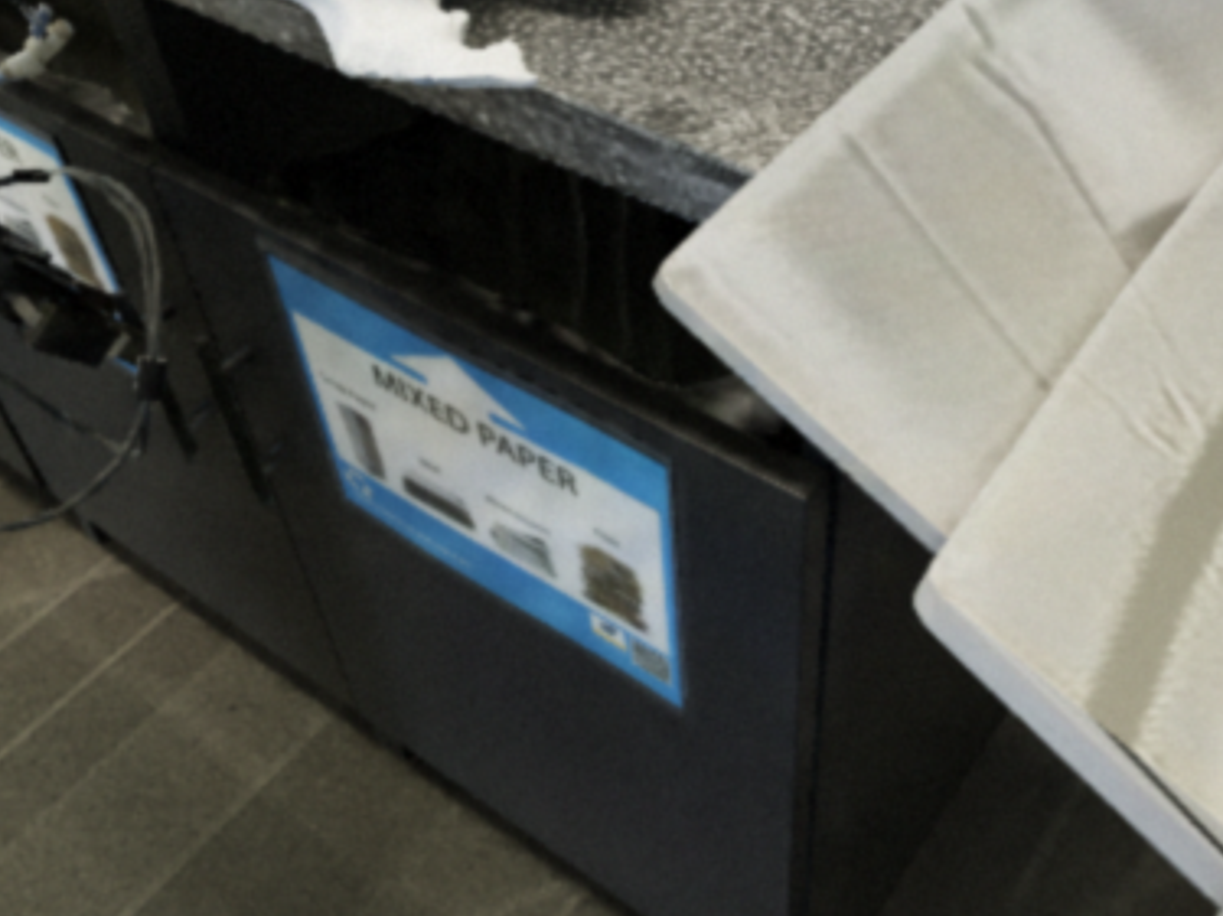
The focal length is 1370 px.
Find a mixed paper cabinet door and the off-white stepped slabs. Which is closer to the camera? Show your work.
Mixed paper cabinet door: at (461, 594), depth ≈ 91.1 cm
Off-white stepped slabs: at (1051, 86), depth ≈ 41.4 cm
Depths: 41.4 < 91.1
Closer to the camera: off-white stepped slabs
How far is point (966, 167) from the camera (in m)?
0.386
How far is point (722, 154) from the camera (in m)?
0.481
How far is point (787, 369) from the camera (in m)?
0.335
